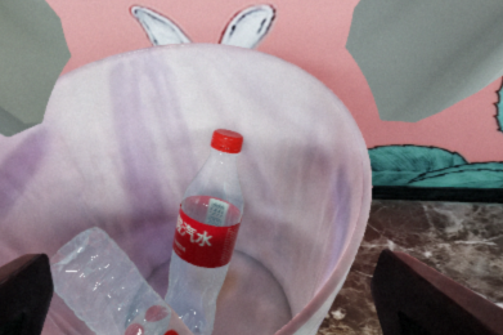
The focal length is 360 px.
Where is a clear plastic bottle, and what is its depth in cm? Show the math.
Pixel: (219, 192)
Opposite edges: (173, 237), (232, 252)
Size in pixels = sqrt((232 - 173)^2 + (252 - 237)^2) = 61 px
Actual size ≈ 6.0 cm
Distance = focal length * actual size / size in pixels = 360 * 6.0 / 61 = 35.4 cm
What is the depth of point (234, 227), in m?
0.344
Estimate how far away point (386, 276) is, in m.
0.096
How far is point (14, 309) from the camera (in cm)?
8.5
